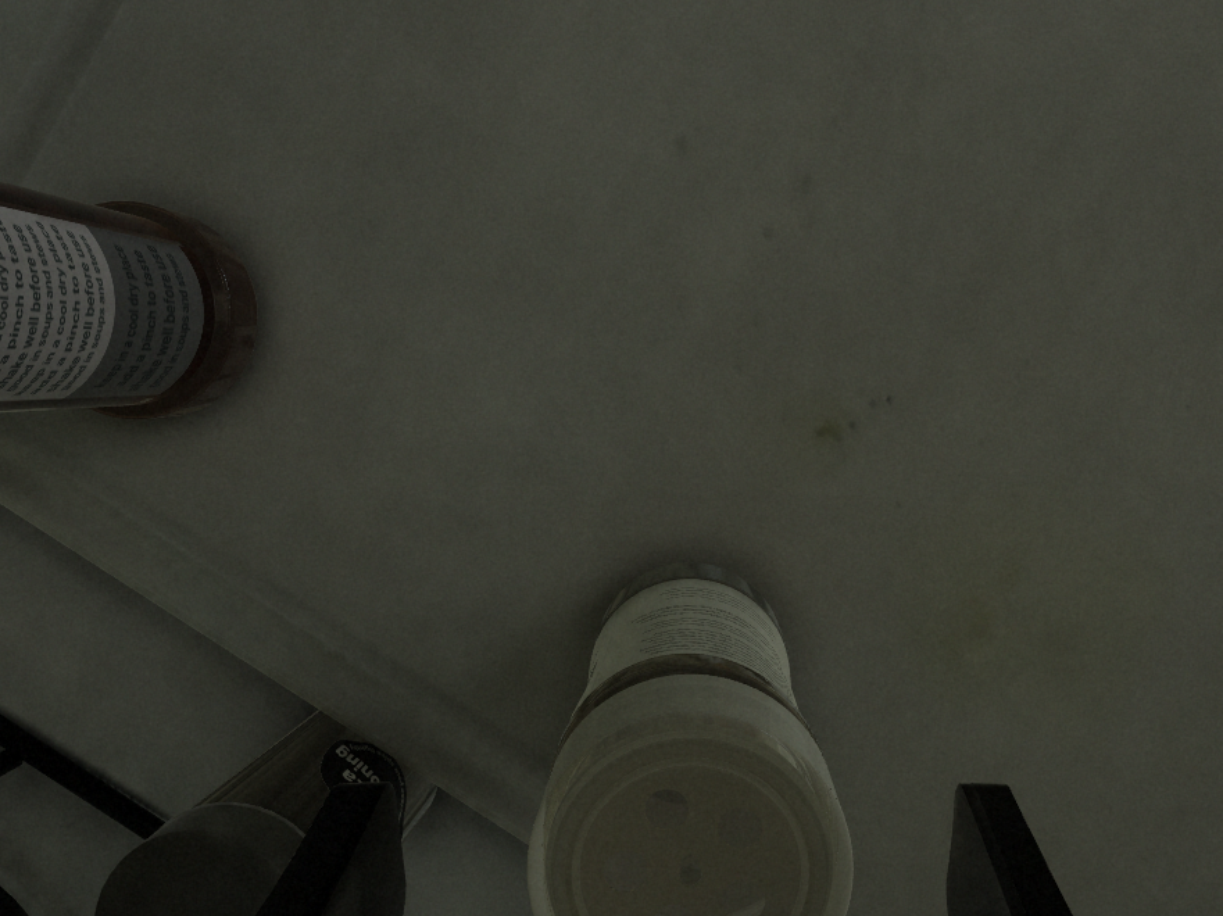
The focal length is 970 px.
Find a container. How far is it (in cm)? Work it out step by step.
Pixel: (669, 855)
Edge pixels: (530, 837), (849, 837)
Apparent size = 849 - 530 = 319 px
True size ≈ 4.2 cm
Depth = focal length · true size / apparent size = 970 · 4.2 / 319 = 12.8 cm
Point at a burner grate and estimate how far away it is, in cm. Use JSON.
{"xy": [128, 813], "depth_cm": 28.7}
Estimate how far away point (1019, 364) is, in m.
0.226
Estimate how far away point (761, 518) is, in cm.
23.2
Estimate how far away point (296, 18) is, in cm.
22.5
